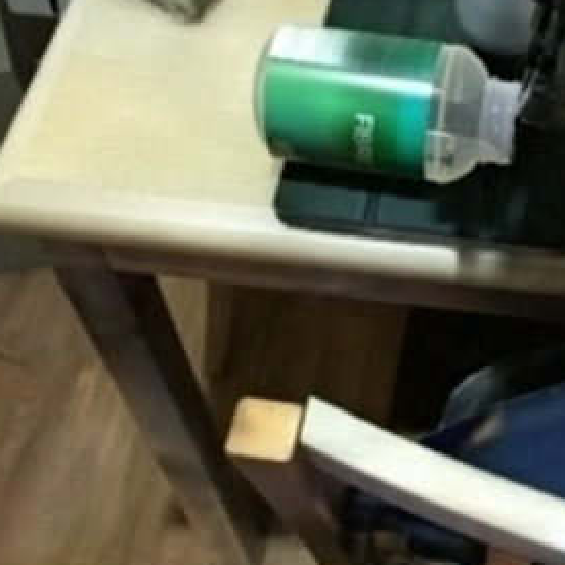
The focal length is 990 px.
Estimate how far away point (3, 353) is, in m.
1.473
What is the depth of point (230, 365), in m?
1.463
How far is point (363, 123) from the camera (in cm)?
57.3
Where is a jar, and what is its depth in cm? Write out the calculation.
Location: (303, 119)
Opposite edges: (253, 87), (513, 122)
Size in pixels = sqrt((513 - 253)^2 + (122 - 87)^2) = 262 px
Physical size ≈ 15.3 cm
Distance = focal length * physical size / size in pixels = 990 * 15.3 / 262 = 57.8 cm
